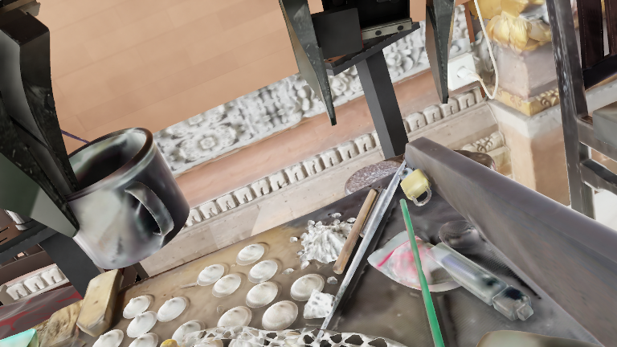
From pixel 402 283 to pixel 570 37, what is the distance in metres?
0.938

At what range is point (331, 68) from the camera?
830 mm

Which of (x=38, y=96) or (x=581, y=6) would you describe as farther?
(x=581, y=6)

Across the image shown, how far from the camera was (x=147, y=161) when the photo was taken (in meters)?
0.296

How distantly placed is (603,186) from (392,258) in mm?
979

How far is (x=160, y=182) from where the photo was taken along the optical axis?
0.305m

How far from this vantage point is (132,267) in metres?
1.307

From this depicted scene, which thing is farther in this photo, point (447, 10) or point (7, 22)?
point (447, 10)

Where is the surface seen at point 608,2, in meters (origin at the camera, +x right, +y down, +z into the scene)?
(0.657, -0.374, 1.023)

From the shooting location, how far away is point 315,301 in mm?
344

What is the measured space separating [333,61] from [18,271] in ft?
3.499

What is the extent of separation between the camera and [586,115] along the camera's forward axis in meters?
1.106

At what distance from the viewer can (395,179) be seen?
441mm

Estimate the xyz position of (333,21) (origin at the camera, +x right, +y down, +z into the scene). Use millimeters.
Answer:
(21, -130, 399)

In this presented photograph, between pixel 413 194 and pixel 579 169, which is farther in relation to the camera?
pixel 579 169

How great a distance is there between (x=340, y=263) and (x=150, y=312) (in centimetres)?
17.7

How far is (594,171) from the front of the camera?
1118mm

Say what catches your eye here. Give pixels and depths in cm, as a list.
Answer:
- round domed disc (283, 315): 34.5 cm
- dark grey mug (113, 206): 28.3 cm
- clear tube (496, 293): 28.8 cm
- plastic bag (386, 260): 36.2 cm
- wooden block (104, 304): 43.3 cm
